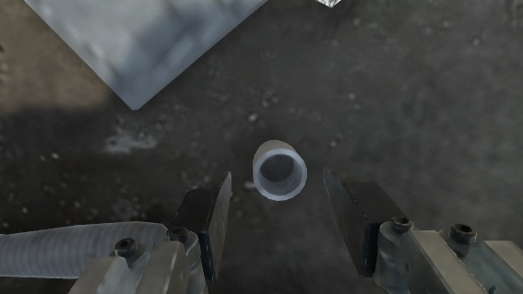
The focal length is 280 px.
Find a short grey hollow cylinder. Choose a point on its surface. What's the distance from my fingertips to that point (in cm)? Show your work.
Where the fingertips would meet: at (277, 173), depth ≈ 14.0 cm
Short grey hollow cylinder: at (283, 182), depth ≈ 15.9 cm
Ahead = object depth - fingertip depth = 15.9 - 14.0 = 1.9 cm
Right of the fingertips ≈ 0.6 cm
Down from the fingertips ≈ 0.5 cm
Straight-line distance = √(ahead² + right² + down²) = √(1.9² + 0.6² + 0.5²) = 2.1 cm
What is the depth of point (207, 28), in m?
0.152
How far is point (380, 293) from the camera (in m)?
0.079
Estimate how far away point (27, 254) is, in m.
0.162
